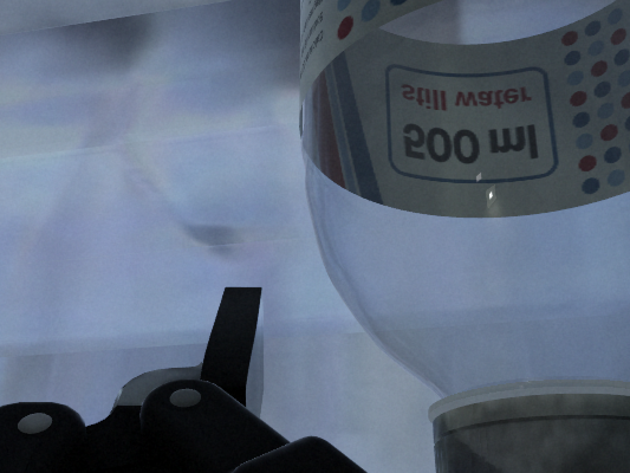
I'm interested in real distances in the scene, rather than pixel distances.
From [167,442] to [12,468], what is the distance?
0.018 m

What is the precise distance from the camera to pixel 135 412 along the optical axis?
121 millimetres

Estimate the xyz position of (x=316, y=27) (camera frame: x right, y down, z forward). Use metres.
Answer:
(0.000, -0.029, 0.119)

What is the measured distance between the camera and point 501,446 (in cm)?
9.6

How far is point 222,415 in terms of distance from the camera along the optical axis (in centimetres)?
10.9

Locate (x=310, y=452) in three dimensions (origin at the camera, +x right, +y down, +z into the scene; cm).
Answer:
(-0.1, 2.4, 9.4)

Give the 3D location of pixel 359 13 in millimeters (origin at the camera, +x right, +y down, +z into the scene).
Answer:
(6, -28, 109)

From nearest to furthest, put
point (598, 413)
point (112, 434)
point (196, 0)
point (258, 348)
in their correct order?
1. point (598, 413)
2. point (112, 434)
3. point (258, 348)
4. point (196, 0)

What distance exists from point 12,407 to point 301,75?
0.060 metres

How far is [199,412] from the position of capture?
11.0cm

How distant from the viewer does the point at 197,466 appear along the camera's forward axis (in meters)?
0.101

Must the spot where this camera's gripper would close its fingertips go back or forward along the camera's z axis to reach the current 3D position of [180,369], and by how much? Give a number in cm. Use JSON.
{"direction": "back", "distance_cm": 3.9}

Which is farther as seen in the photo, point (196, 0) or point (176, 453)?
point (196, 0)

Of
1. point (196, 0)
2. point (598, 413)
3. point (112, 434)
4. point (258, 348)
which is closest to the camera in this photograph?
point (598, 413)

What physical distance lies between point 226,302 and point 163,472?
4.6 centimetres

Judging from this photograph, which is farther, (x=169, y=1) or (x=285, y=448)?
(x=169, y=1)

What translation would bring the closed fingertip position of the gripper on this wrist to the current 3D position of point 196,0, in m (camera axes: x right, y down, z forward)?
(-0.073, -0.101, 0.141)

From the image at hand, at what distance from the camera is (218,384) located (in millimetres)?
122

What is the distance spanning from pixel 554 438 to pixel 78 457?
0.057 meters

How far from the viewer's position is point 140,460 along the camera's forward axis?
0.110 m

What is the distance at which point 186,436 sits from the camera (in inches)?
4.13

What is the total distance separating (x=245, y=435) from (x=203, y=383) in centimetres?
1.4

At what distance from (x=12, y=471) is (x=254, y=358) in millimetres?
46

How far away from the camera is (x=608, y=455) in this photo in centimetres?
9.3

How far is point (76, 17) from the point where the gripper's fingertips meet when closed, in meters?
0.214

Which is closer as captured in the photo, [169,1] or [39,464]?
[39,464]
